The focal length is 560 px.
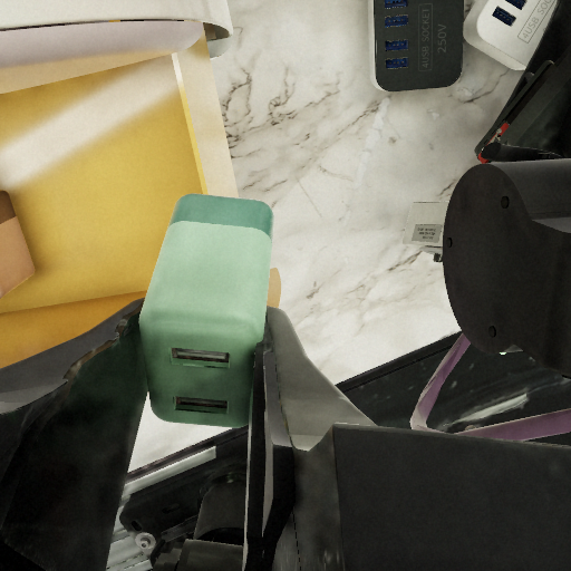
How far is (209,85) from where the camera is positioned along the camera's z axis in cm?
24.6

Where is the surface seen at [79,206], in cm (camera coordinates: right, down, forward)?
(-10.5, -4.0, 28.4)

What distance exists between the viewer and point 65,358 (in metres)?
0.096

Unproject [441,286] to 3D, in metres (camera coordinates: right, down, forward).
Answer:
(0.110, 0.000, 0.395)

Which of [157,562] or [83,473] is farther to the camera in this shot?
[157,562]

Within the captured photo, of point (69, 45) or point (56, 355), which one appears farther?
point (69, 45)

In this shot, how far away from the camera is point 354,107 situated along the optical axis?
35.5cm

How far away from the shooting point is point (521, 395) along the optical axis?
421 mm

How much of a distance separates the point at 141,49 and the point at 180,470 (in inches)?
14.71

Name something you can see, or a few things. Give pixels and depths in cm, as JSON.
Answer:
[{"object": "green plug", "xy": [187, 317], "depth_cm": 11.5}]

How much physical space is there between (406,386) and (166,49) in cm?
31.6

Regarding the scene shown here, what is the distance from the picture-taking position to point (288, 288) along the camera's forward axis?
40.0cm

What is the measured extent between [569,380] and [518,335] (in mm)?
308

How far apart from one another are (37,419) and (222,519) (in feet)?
1.121

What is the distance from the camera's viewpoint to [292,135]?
36.2cm

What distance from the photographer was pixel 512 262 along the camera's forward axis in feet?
0.497

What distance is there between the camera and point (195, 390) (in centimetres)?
13.0

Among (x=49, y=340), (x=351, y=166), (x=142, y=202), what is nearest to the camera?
(x=49, y=340)
